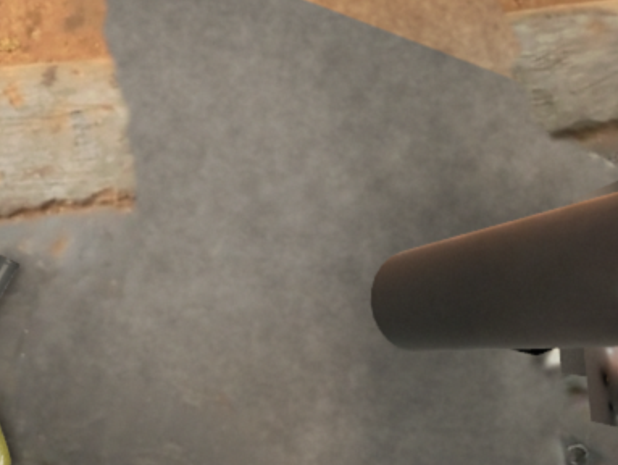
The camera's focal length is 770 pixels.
**Question:** Which is at a greater distance from the camera, the spot at 167,459 or the spot at 496,281?
Options: the spot at 167,459 | the spot at 496,281
**Answer:** the spot at 167,459

**Question:** Compute the depth of the spot at 339,29 in camera coordinates.
Options: 57.6 centimetres | 83.0 centimetres | 119.5 centimetres
**Answer:** 119.5 centimetres

**Question:** What distance separates the spot at 299,418 from the camera?
Options: 69.5 centimetres | 111.9 centimetres
**Answer:** 111.9 centimetres

**Question:** Given 260 centimetres, is the spot at 204,181 nearer the camera than that?
Options: No | Yes
**Answer:** Yes

**Question:** Would the spot at 250,244 be farther from the viewpoint than the spot at 542,251?
Options: Yes | No
**Answer:** Yes

**Question:** What is the Euclidean distance between the spot at 542,251 and the spot at 339,29?
Options: 234.8 centimetres | 98.5 centimetres | 362.5 centimetres | 152.1 centimetres
**Answer:** 98.5 centimetres

